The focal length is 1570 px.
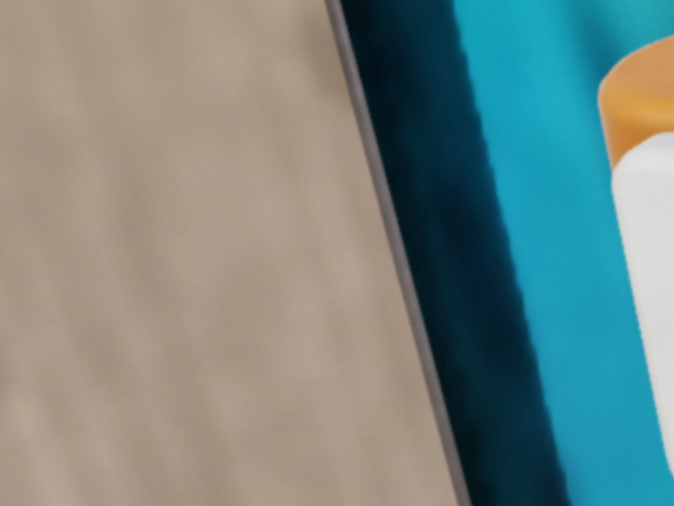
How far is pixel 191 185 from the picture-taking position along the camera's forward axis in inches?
4.24

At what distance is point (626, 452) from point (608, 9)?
43 millimetres

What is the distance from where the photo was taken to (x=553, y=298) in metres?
0.14

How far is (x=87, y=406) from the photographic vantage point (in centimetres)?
11.5

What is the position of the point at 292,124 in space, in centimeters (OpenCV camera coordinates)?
(-0.3, -0.9, 10.6)

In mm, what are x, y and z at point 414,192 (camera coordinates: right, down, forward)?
(7, -5, 136)

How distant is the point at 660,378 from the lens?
0.09 m

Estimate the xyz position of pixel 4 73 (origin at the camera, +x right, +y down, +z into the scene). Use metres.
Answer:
(-0.022, -0.012, 0.103)

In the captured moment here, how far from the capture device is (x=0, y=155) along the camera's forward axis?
0.11m

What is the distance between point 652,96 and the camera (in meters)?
0.09

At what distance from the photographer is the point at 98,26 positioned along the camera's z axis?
0.10 m

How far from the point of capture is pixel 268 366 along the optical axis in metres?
0.12

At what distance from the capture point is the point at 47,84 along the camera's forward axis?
10.4 cm
